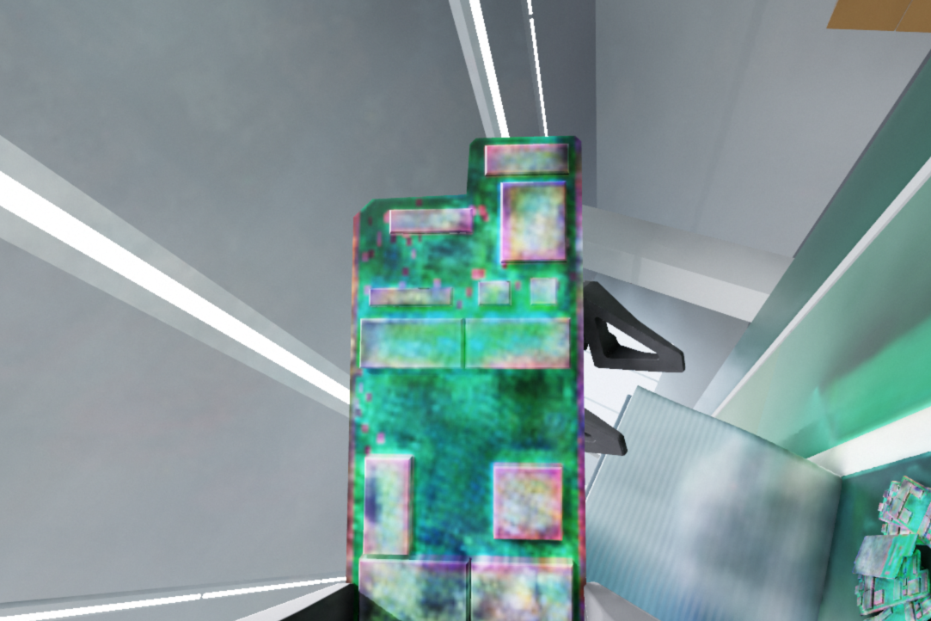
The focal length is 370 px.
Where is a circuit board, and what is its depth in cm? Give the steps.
Position in the image: (501, 467)
Edge pixels: (349, 427), (584, 427)
Size in the image = 584 - 349 = 235 px
Real size ~ 3.9 cm
Distance from the camera = focal length * real size / size in the image = 370 * 3.9 / 235 = 6.1 cm
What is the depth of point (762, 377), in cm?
107.4
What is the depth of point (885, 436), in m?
0.41
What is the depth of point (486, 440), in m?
0.06
